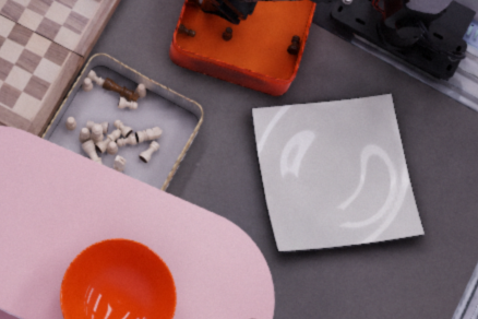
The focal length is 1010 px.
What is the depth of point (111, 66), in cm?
147.8
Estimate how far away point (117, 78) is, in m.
1.488
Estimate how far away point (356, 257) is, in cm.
140.8
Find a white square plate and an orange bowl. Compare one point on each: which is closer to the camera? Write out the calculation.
White square plate: at (327, 169), depth ≈ 144.4 cm
Orange bowl: at (116, 311), depth ≈ 101.2 cm
Depths: 101.2 < 144.4
Answer: orange bowl
